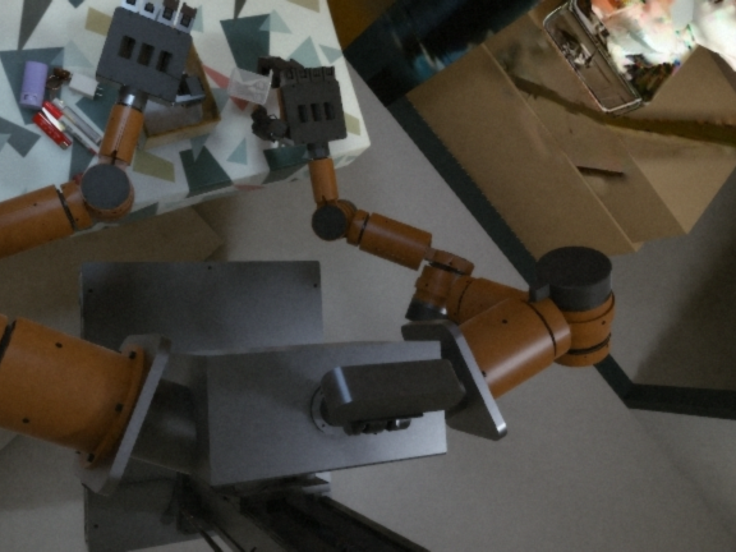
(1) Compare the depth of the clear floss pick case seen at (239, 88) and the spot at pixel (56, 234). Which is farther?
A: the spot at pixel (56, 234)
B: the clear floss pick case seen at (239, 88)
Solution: B
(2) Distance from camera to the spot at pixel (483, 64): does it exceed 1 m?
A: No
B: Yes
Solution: B
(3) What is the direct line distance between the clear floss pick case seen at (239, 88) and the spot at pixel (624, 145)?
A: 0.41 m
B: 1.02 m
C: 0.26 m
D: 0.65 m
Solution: B
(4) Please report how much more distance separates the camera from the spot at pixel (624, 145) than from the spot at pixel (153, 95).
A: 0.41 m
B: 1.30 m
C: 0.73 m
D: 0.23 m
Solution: C
